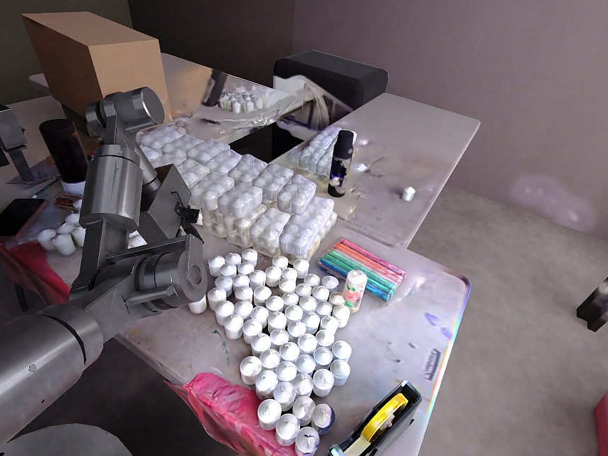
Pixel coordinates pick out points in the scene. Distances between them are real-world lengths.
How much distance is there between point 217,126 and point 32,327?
129.5cm

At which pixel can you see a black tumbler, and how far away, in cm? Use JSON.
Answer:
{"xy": [60, 149], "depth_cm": 91.9}

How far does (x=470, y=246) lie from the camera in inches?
82.38

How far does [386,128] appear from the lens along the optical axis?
5.285 ft

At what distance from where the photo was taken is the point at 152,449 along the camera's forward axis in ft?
4.01

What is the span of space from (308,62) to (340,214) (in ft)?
4.20

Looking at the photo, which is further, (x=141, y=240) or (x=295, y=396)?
(x=141, y=240)

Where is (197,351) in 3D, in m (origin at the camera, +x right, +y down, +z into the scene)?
(-0.208, 0.243, 0.683)

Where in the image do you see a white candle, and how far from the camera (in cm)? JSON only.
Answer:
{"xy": [339, 373], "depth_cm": 62.5}

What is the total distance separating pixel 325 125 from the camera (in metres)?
1.99

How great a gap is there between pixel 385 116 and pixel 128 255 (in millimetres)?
1554

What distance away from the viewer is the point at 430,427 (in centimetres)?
132.5

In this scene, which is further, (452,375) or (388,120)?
(388,120)

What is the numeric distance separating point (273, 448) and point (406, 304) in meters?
0.42

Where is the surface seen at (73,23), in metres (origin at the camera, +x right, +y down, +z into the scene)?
(-0.710, -0.637, 1.101)

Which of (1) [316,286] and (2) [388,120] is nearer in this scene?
(1) [316,286]

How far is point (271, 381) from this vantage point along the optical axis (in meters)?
0.60

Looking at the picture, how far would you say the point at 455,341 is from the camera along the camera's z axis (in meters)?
1.60

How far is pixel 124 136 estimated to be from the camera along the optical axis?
1.811ft
